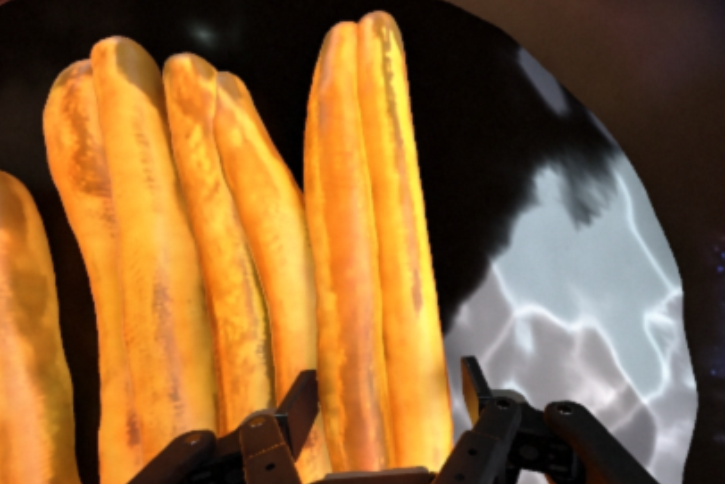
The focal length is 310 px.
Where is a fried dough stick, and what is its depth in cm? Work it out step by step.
Location: (347, 209)
Endpoints: (312, 253), (428, 238)
Span in the image = √((428 - 312)² + (253 - 238)²) = 117 px
Actual span ≈ 5.7 cm
Depth = focal length × actual span / span in the image = 310 × 5.7 / 117 = 15.1 cm
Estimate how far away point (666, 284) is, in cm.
17.0
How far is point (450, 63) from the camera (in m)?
0.17
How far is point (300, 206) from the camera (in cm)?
15.7
